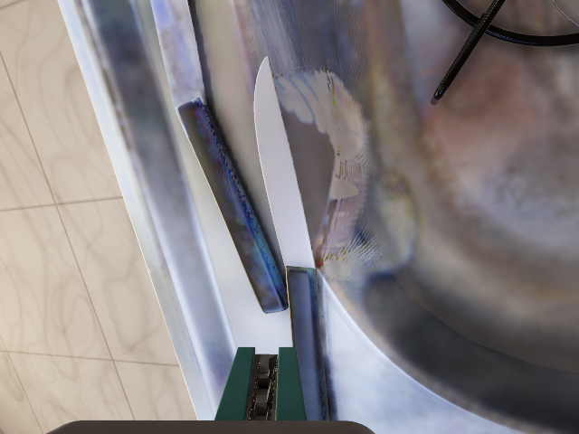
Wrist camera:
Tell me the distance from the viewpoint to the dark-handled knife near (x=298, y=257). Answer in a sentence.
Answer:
From the viewpoint of this photo, the dark-handled knife near (x=298, y=257) is 23.2 cm away.
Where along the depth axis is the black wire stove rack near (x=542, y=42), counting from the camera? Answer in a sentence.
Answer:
The black wire stove rack near (x=542, y=42) lies at roughly 23.6 cm from the camera.
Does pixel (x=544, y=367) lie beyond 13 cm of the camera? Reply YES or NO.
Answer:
YES.
